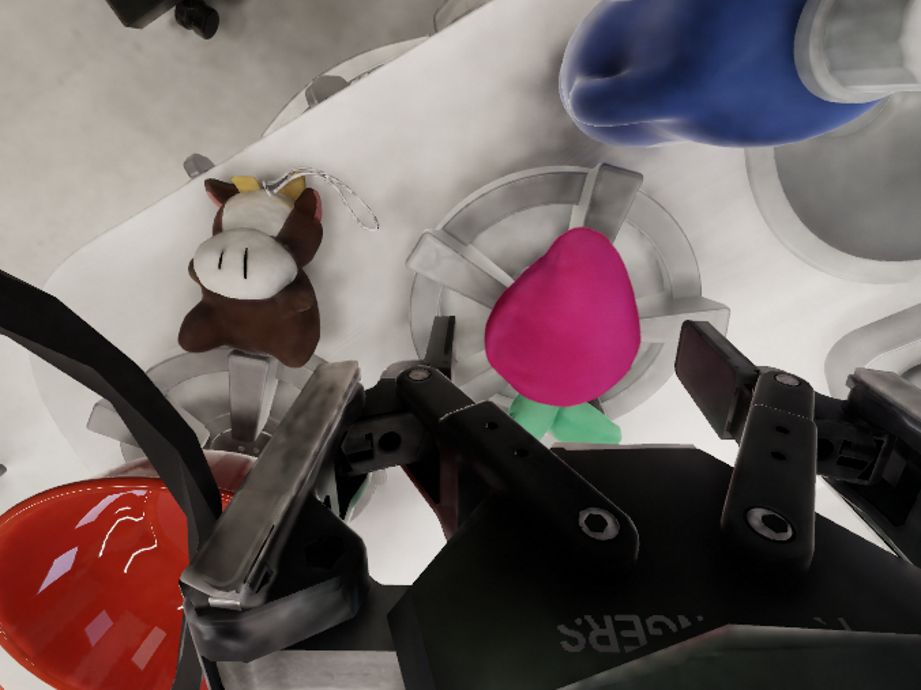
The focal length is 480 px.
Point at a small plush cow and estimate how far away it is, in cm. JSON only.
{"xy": [251, 267], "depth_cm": 17.3}
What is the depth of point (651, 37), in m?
0.11
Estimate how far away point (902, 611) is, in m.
0.07
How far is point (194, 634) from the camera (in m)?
0.06
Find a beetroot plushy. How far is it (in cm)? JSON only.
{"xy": [578, 351], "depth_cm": 16.6}
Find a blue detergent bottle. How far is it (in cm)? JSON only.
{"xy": [707, 67], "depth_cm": 9.3}
